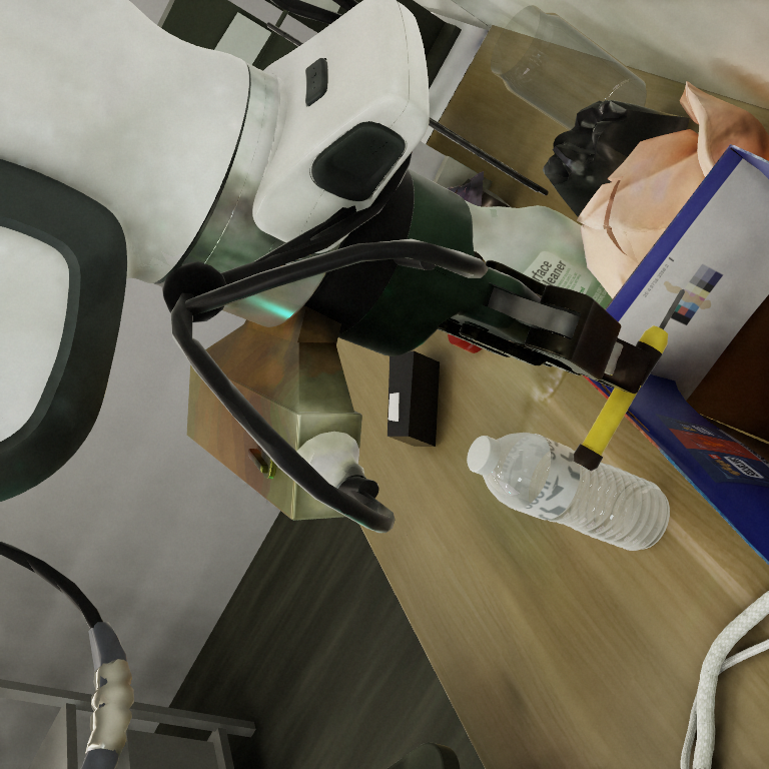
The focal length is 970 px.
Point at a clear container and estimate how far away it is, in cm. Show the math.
Position in the image: (543, 45)
Opposite edges: (541, 111), (593, 41)
Span in pixels = √((593 - 541)² + (111 - 41)²) = 87 px
Actual span ≈ 9.1 cm
Distance from the camera = focal length · actual span / span in pixels = 970 · 9.1 / 87 = 101.5 cm
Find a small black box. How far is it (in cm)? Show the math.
Position in the image: (407, 394)
Opposite edges: (388, 397), (437, 399)
Span in pixels = √((437 - 388)² + (399 - 397)²) = 49 px
Actual span ≈ 6.3 cm
Distance from the camera = focal length · actual span / span in pixels = 970 · 6.3 / 49 = 124.7 cm
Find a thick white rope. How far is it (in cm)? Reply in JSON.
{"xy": [727, 640], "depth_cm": 70.5}
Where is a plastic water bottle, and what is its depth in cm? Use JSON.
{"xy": [580, 503], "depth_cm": 75.6}
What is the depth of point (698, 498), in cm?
79.9
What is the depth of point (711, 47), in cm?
80.0
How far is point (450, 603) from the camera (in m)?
1.021
